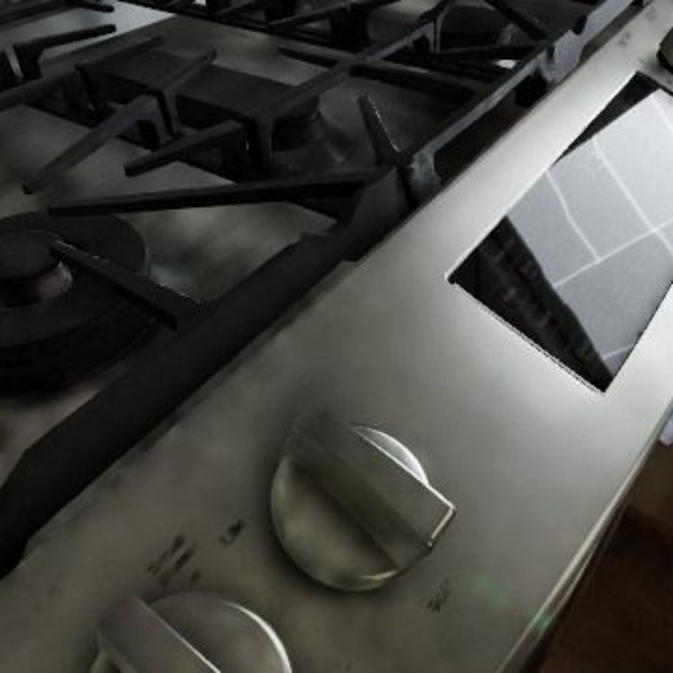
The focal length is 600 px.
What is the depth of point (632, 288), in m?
0.305
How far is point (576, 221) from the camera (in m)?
0.324
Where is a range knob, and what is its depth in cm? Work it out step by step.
Pixel: (348, 472)
Edge pixels: (277, 469), (434, 547)
Apparent size = √((434 − 277)² + (547 − 469)²) = 175 px
Real size ≈ 5.2 cm
Depth = focal length × real size ÷ apparent size = 600 × 5.2 ÷ 175 = 17.8 cm
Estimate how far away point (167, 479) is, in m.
0.185
